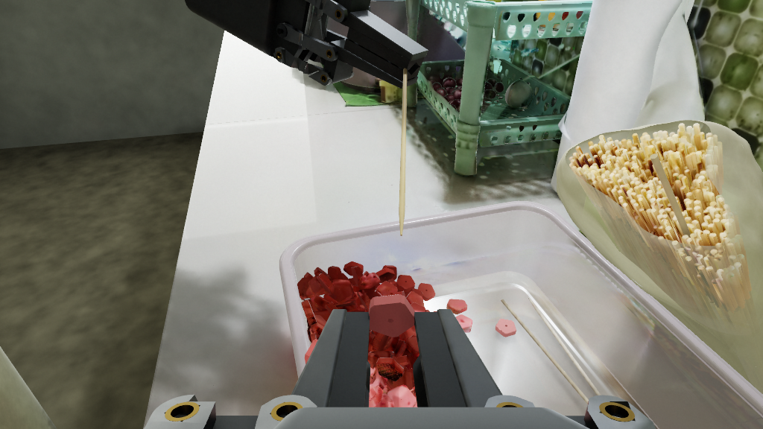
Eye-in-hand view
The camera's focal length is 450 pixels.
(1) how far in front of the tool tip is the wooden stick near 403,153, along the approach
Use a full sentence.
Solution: In the pointing direction, the distance still to close between the jaws and the wooden stick near 403,153 is 9.0 cm.
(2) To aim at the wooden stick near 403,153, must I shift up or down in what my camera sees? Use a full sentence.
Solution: In image space, the end effector points at the wooden stick near 403,153 after moving up.
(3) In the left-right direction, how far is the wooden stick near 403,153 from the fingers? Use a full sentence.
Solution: With respect to the gripper tips, the lateral displacement of the wooden stick near 403,153 is 0.8 cm right.
